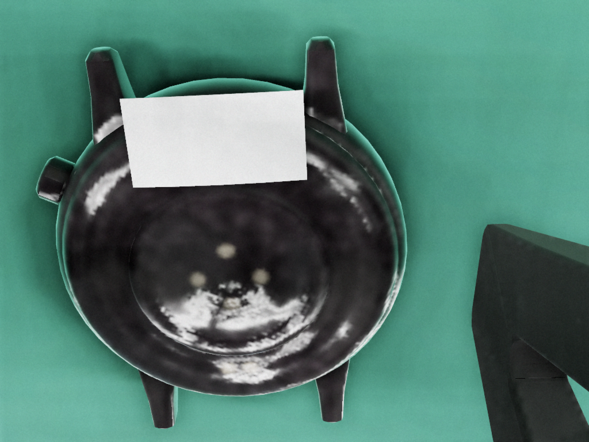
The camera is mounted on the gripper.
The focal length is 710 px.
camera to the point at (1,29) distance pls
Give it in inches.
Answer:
3.4 inches.
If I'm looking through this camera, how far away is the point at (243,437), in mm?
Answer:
116 millimeters.
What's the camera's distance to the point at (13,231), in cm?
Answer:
9.8 centimeters.
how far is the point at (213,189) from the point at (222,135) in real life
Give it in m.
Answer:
0.007 meters.
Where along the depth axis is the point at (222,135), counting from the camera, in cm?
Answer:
7.9 centimeters.
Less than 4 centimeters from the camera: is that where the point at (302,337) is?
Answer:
No.
